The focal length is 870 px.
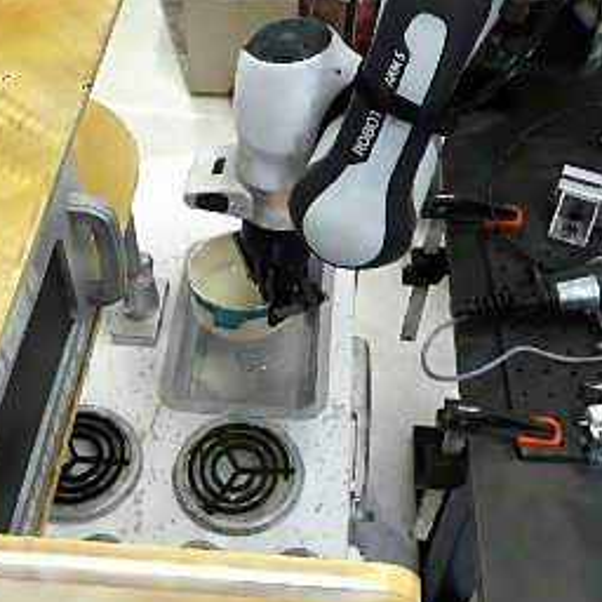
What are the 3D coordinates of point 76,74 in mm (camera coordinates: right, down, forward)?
(-162, -163, 627)

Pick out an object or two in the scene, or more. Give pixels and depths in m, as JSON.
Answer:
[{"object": "open carton", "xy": [212, 62], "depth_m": 2.121}]

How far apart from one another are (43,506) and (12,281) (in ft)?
0.61

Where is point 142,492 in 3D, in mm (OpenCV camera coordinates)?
(-160, 193, 880)

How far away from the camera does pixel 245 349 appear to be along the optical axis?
1.08m

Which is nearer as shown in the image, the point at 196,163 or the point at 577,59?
the point at 196,163

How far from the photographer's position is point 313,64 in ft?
2.19

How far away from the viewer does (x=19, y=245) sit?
519 millimetres

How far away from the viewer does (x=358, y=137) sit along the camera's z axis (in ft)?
1.95

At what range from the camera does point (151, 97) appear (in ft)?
7.18

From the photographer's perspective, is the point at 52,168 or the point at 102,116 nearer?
the point at 52,168

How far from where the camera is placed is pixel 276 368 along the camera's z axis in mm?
1063

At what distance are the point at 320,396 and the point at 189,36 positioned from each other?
136.0cm

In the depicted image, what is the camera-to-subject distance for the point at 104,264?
2.124 feet

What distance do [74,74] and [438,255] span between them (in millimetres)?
480

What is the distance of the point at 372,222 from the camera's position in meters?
0.63

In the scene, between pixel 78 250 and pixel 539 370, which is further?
pixel 539 370

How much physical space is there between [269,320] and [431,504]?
255mm
